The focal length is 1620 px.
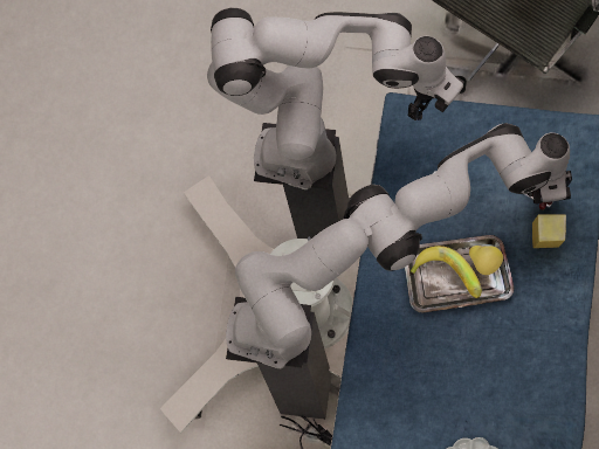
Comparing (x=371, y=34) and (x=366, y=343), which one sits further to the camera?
(x=366, y=343)

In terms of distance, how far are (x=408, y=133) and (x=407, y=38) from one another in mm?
524

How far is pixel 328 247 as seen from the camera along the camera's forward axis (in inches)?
150.00

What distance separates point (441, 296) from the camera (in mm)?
4264

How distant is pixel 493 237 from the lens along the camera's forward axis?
428.7cm

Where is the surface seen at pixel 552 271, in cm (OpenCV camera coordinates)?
(66.6, 12.4, 426.2)

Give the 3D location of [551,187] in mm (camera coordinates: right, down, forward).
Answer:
(632, -92, 4066)

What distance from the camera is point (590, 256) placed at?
4267 mm

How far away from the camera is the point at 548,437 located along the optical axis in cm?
412.5

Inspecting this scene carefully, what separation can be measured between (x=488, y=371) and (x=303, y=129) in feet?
2.61

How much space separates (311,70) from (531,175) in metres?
0.61

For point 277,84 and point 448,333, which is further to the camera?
point 448,333

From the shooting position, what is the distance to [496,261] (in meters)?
4.22

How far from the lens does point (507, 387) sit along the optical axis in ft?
13.70

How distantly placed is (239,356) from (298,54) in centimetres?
89.0

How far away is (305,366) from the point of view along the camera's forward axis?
428.0 cm
